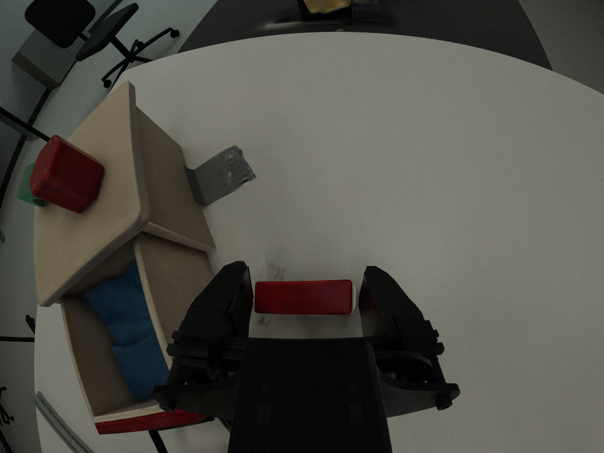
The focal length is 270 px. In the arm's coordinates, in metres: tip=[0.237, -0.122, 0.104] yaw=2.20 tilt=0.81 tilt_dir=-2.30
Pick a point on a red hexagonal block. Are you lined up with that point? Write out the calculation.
Red hexagonal block: at (67, 184)
Spot straight below the gripper: (307, 283)
Error right in the image ≈ -0.136 m
Error up in the image ≈ 0.048 m
Image right, in the arm's axes = (cos(yaw), sin(yaw)) = (cos(2.20), sin(2.20)) = (-0.589, 0.808)
Image up, in the arm's axes = (-sin(yaw), cos(yaw)) = (-0.808, -0.589)
Move = error right × image right + error up × image up = -0.136 × (-0.589, 0.808) + 0.048 × (-0.808, -0.589) = (0.041, -0.138) m
New position = tip + move = (0.237, -0.122) + (0.041, -0.138) = (0.278, -0.260) m
Length of the move = √(0.041² + (-0.138)²) = 0.144 m
Lined up (within 0.02 m)? 0.144 ≥ 0.02, so no
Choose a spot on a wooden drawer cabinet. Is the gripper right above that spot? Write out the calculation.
Wooden drawer cabinet: at (150, 167)
Spot straight below the gripper: (307, 283)
Error right in the image ≈ -0.121 m
Error up in the image ≈ 0.082 m
Image right, in the arm's axes = (cos(yaw), sin(yaw)) = (cos(2.20), sin(2.20)) = (-0.589, 0.808)
Image up, in the arm's axes = (-sin(yaw), cos(yaw)) = (-0.808, -0.589)
Move = error right × image right + error up × image up = -0.121 × (-0.589, 0.808) + 0.082 × (-0.808, -0.589) = (0.005, -0.146) m
New position = tip + move = (0.237, -0.122) + (0.005, -0.146) = (0.242, -0.268) m
Length of the move = √(0.005² + (-0.146)²) = 0.146 m
Lined up (within 0.02 m)? 0.146 ≥ 0.02, so no
